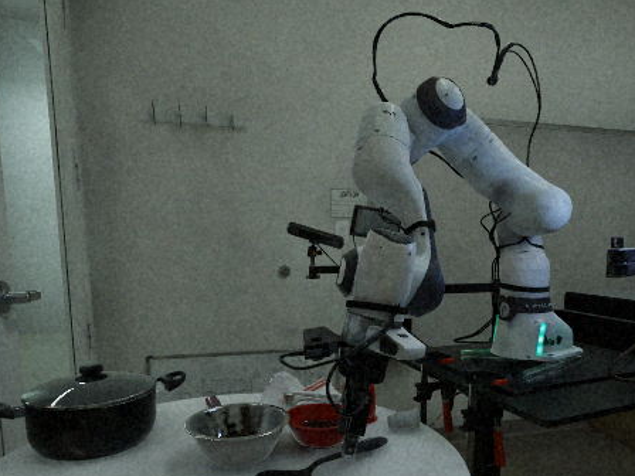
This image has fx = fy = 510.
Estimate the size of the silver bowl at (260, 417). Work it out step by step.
Actual span ≈ 16.2 cm
Edges: (189, 434), (280, 434)
Span in pixels = 280 - 189 = 91 px
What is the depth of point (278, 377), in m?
1.282
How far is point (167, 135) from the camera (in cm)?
221.8
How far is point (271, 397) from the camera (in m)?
1.281
